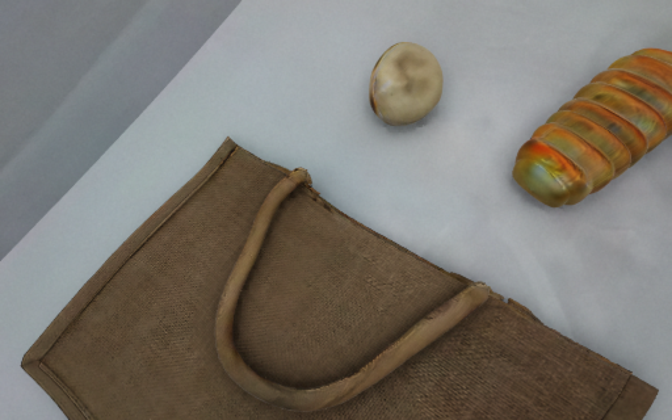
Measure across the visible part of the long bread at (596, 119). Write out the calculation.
Real size: about 6.7 cm
Endpoints: (576, 94), (632, 165)
Size in pixels = sqrt((632 - 576)^2 + (165 - 94)^2) = 90 px
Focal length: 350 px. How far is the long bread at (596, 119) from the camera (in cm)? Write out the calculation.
Distance = focal length * real size / size in pixels = 350 * 6.7 / 90 = 26.1 cm
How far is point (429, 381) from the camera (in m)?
0.24
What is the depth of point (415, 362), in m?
0.24
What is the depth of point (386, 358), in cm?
23.4
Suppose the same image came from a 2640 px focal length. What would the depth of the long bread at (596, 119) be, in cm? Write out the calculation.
Distance = focal length * real size / size in pixels = 2640 * 6.7 / 90 = 196.5 cm
